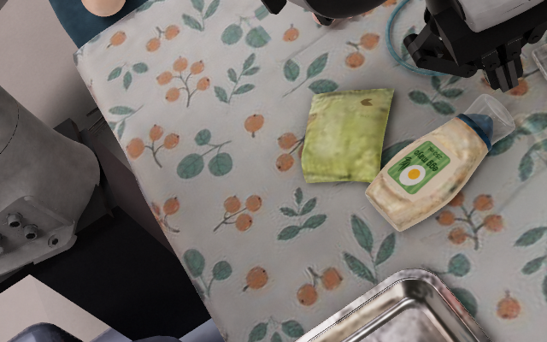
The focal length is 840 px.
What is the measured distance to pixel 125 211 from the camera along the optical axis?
101.4 centimetres

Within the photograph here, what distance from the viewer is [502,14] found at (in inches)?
18.92

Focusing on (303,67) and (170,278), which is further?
(170,278)

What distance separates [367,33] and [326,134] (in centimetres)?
14.8

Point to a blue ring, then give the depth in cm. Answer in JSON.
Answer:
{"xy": [398, 6], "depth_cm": 97.9}

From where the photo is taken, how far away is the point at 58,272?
1.041 meters

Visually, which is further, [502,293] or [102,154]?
[102,154]

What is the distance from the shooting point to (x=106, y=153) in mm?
1104

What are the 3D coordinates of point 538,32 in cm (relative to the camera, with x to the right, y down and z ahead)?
(19.7, -10.2, 62.6)

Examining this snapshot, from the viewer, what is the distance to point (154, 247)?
3.563 ft

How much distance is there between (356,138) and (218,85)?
0.216m

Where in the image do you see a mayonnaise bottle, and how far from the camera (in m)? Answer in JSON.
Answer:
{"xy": [445, 149], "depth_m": 0.820}

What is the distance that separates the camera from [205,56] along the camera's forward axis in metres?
1.064

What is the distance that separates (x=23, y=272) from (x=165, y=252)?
190mm

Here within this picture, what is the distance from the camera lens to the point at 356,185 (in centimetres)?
88.7

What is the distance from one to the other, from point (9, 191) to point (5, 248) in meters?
0.097

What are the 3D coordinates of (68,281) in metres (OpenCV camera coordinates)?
(-0.258, 0.139, 1.063)

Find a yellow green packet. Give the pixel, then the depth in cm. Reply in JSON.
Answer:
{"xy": [336, 119], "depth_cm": 92.0}

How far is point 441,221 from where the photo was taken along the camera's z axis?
830mm

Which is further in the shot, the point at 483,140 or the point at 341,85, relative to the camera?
the point at 341,85
